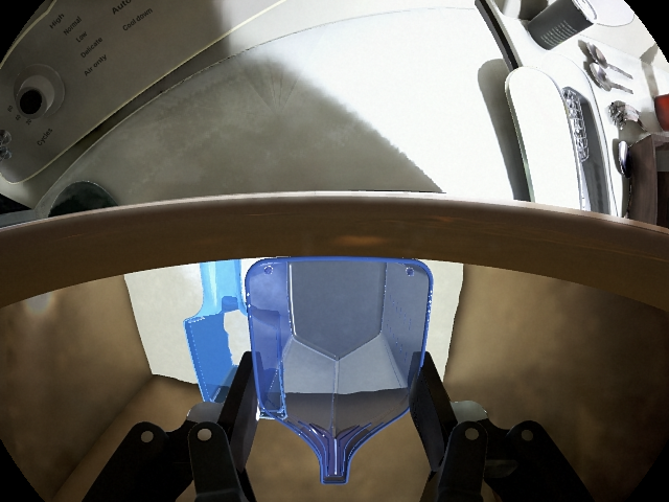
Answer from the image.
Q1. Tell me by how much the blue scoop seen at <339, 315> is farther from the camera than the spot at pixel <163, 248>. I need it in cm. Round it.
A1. Just about 13 cm.

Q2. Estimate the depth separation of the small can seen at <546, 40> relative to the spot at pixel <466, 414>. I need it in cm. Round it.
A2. Roughly 9 cm farther from the camera.

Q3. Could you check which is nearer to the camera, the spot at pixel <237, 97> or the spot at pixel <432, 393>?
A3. It's the spot at pixel <432, 393>.

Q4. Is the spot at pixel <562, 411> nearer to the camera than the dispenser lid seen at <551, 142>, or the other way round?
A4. the spot at pixel <562, 411>

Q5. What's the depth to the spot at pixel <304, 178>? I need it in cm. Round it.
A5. The depth is 21 cm.

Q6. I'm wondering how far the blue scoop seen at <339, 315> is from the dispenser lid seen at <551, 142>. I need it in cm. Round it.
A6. Best guess: 25 cm.

